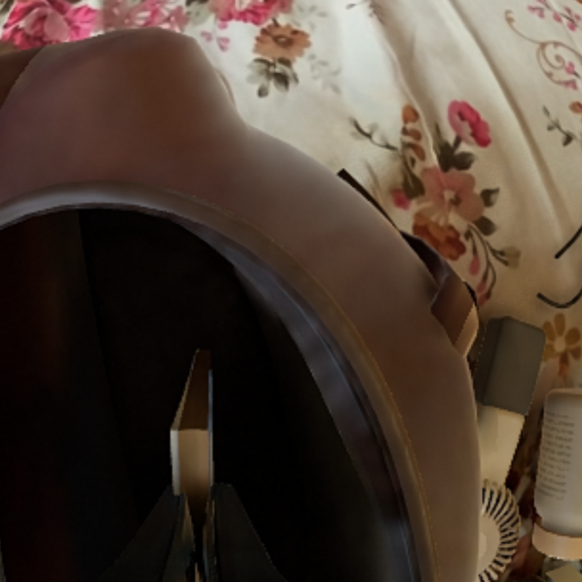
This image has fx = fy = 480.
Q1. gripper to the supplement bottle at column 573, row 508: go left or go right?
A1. Going by the photo, right.

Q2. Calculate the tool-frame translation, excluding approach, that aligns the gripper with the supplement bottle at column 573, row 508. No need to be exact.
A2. You'd move 8 in to the right and 4 in down.

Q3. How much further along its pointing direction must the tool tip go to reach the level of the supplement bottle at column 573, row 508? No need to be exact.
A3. 3 in more.

